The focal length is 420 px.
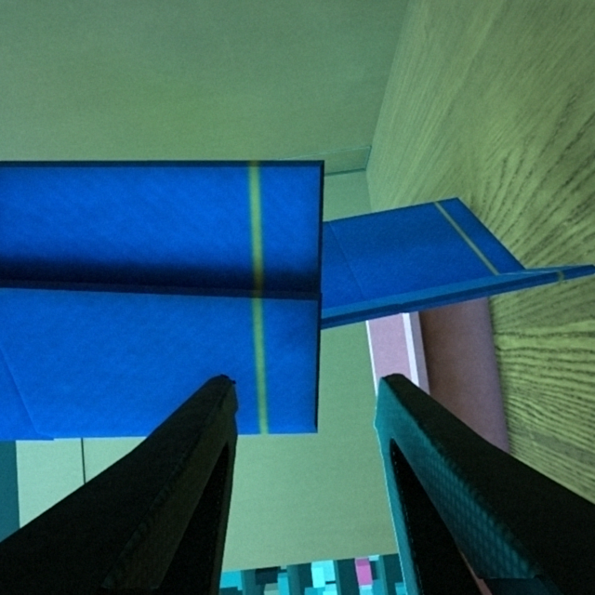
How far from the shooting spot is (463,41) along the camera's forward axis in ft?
1.11

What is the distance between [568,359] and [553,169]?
11.1 centimetres

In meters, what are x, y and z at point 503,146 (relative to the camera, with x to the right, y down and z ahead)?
(0.144, -0.106, 0.295)

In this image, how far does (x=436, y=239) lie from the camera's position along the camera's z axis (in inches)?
9.08

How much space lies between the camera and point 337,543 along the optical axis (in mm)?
807

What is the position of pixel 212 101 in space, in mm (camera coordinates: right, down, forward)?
(-120, -277, 595)

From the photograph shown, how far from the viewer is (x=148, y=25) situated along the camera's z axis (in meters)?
0.45

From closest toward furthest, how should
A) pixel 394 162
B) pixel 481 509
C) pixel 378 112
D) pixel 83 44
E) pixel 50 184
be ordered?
pixel 481 509 < pixel 50 184 < pixel 83 44 < pixel 394 162 < pixel 378 112

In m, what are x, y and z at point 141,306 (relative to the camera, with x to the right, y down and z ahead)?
(-0.038, 0.002, 0.103)

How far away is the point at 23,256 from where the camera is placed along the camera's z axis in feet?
0.34

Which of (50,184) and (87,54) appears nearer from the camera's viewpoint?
(50,184)

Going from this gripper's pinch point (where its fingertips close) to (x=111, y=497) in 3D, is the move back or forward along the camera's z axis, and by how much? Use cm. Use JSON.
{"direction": "back", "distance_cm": 4.8}

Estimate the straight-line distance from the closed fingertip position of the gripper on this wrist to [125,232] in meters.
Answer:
0.06

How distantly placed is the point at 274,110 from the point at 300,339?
0.60 m

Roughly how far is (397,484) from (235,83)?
585 millimetres

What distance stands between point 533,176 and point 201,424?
10.60 inches

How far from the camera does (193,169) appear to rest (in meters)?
0.10

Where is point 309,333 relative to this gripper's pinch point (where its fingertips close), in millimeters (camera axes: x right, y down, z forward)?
(1, -14, 8)

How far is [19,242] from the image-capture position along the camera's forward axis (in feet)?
0.33

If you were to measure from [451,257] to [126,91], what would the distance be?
1.692 ft

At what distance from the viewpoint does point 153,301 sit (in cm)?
10.3

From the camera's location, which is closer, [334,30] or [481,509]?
[481,509]

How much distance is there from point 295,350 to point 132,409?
5.0 centimetres

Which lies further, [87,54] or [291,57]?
[291,57]

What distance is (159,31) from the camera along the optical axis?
46.1cm

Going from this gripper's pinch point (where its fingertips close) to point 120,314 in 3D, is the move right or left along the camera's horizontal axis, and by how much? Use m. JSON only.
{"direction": "left", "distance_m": 0.046}

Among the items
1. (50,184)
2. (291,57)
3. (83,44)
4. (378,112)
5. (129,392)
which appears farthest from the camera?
(378,112)
